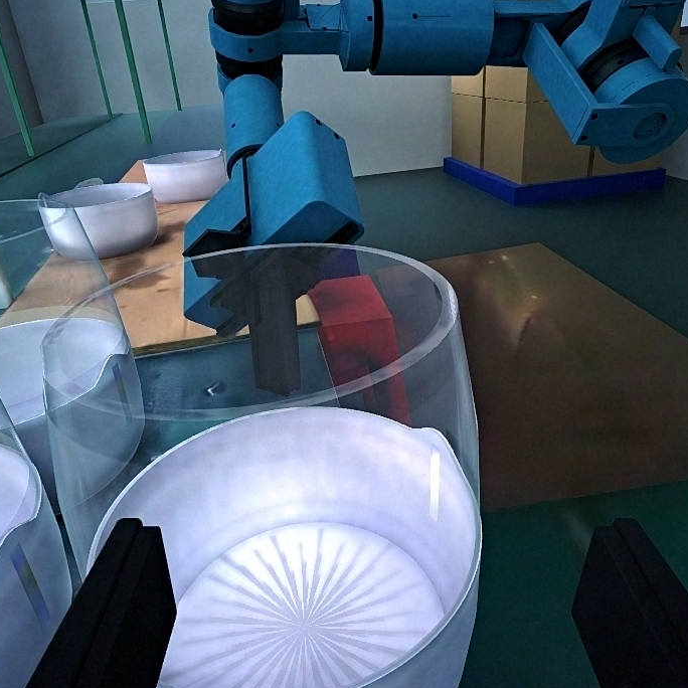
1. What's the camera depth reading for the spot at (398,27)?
0.447 m
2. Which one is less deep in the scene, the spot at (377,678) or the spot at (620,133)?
The spot at (377,678)
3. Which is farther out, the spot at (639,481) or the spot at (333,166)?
The spot at (639,481)
